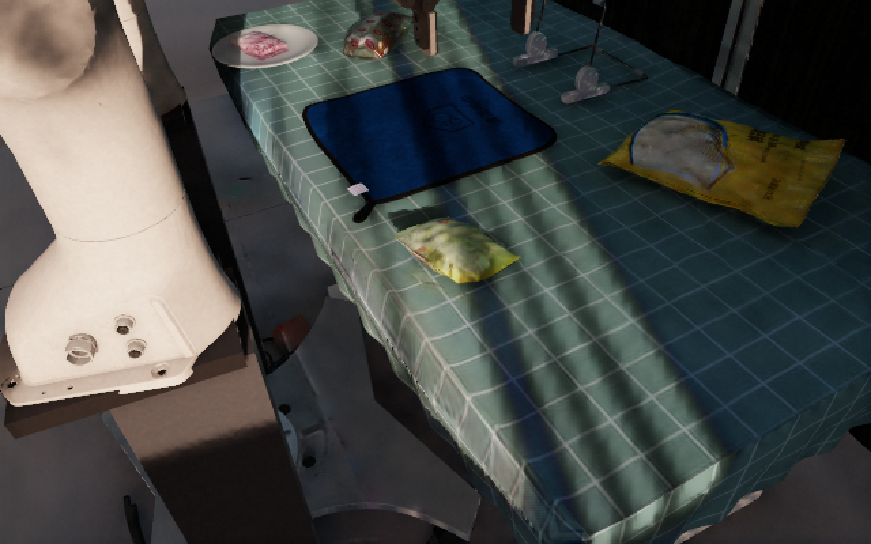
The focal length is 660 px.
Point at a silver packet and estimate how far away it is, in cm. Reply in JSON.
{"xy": [357, 41], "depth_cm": 111.4}
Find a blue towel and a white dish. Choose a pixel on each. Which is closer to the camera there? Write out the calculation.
Blue towel: pixel (395, 144), depth ≈ 91.4 cm
White dish: pixel (308, 41), depth ≈ 119.1 cm
Depths: 91.4 < 119.1
Closer to the camera: blue towel
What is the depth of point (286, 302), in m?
1.67
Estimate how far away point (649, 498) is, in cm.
51.2
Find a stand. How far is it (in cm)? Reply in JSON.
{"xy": [535, 49], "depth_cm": 108.3}
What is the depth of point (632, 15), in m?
1.40
